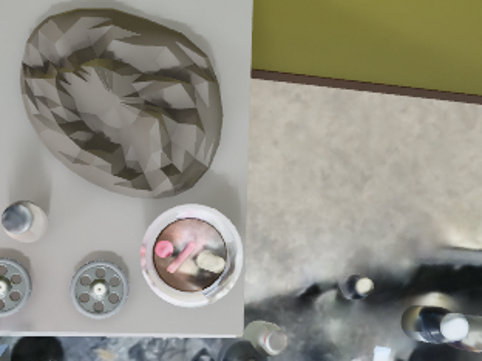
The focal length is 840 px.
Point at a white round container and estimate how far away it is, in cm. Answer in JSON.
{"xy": [159, 287], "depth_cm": 77.4}
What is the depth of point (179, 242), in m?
0.80
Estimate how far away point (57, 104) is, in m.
0.79
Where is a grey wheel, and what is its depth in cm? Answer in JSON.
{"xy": [116, 306], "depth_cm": 79.1}
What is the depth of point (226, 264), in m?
0.82
